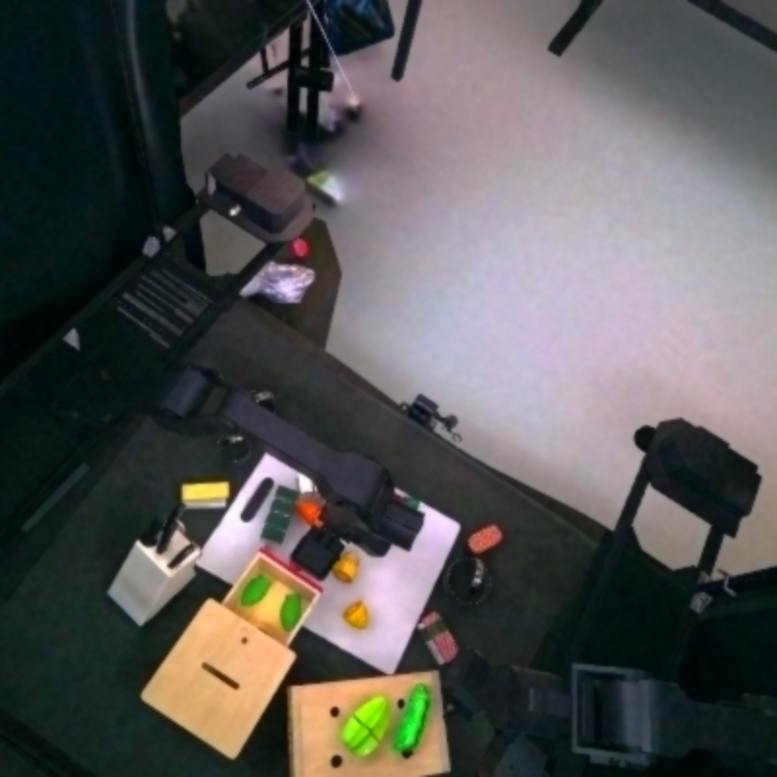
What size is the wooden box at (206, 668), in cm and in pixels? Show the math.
Real size ≈ 15.0 cm
Endpoints: (174, 647), (265, 708)
Size in the image = √((265 − 174)² + (708 − 647)²) = 110 px
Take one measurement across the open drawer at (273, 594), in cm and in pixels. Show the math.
Real size ≈ 11.4 cm
Endpoints: (242, 575), (306, 616)
Size in the image = √((306 − 242)² + (616 − 575)²) = 76 px
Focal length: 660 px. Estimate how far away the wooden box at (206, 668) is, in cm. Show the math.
Depth = focal length × real size / size in the image = 660 × 15.0 / 110 = 90.0 cm
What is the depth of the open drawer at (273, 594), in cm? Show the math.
Depth = focal length × real size / size in the image = 660 × 11.4 / 76 = 99.0 cm
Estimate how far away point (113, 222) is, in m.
1.15
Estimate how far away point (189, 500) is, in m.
1.06
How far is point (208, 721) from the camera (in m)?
0.87
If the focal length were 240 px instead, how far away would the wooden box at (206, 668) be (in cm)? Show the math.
Depth = focal length × real size / size in the image = 240 × 15.0 / 110 = 32.7 cm
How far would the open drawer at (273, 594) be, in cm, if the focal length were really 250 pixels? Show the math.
Depth = focal length × real size / size in the image = 250 × 11.4 / 76 = 37.5 cm
